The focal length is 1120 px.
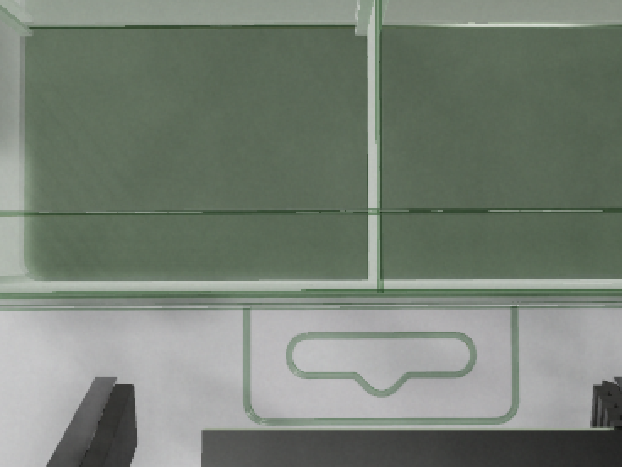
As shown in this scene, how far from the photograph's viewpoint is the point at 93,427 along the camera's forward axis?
168 millimetres

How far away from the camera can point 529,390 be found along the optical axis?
7.93 inches

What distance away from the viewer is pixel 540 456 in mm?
65

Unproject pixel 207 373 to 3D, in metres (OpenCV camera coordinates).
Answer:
(-0.019, 0.025, 0.202)

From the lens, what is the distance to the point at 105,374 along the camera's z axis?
20.2cm

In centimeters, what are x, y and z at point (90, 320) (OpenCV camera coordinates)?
(-4.0, 1.6, 20.2)

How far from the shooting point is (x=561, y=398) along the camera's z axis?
0.660 feet

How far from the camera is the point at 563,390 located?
0.660ft

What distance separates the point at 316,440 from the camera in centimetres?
6.5

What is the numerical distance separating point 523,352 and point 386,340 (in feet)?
0.08

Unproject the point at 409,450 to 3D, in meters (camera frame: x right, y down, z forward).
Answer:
(0.006, 0.013, 0.065)

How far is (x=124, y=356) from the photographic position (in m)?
0.20

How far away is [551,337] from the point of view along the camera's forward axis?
0.661 ft
